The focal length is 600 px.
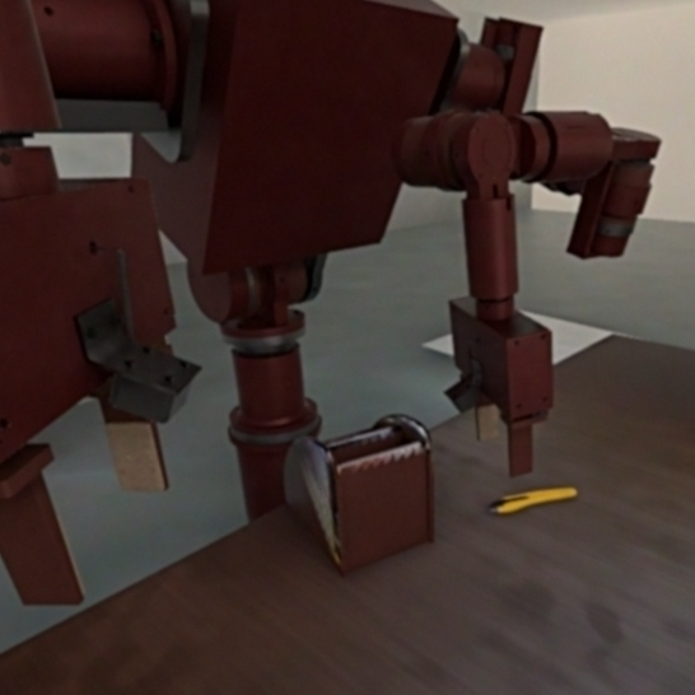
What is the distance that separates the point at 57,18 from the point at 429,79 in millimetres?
391

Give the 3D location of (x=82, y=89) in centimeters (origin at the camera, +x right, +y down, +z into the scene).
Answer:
(-21.0, -20.8, 55.4)

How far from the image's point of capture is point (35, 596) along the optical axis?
9.97 inches

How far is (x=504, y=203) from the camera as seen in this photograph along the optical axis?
0.499 m

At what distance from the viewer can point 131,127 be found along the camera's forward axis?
22.57 inches

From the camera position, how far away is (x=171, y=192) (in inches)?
28.21

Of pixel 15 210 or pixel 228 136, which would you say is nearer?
pixel 15 210

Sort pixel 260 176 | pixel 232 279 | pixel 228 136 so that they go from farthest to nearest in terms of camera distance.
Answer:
pixel 232 279 > pixel 260 176 > pixel 228 136

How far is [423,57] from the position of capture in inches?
27.91

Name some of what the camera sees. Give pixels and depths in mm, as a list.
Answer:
- brown compartment box [376, 518]: 545 mm

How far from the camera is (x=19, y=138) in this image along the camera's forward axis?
233 mm

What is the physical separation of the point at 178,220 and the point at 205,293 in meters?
0.154

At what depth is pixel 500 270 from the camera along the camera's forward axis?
516 mm

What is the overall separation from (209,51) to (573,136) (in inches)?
13.53

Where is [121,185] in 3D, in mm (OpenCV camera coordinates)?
(-93, -68, 282)

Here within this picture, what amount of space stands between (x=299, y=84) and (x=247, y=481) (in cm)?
57.4

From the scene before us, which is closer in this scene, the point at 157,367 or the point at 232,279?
the point at 157,367

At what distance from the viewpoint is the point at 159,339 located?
12.19 inches
